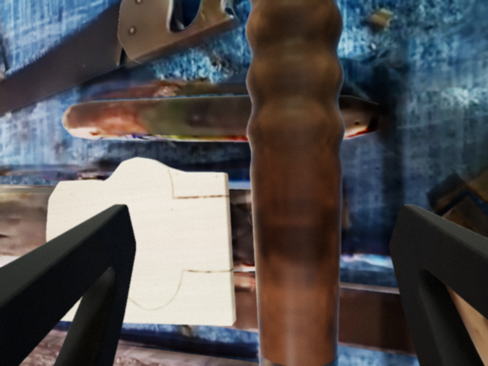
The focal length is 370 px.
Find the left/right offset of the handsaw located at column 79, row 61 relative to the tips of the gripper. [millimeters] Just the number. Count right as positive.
-189
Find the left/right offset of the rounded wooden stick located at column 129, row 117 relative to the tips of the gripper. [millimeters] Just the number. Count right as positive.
-114
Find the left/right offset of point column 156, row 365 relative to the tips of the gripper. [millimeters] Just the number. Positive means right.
-92
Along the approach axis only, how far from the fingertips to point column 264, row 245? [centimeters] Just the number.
2
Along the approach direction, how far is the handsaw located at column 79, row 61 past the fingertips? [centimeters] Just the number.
35
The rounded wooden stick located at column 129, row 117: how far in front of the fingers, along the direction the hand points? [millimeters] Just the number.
258
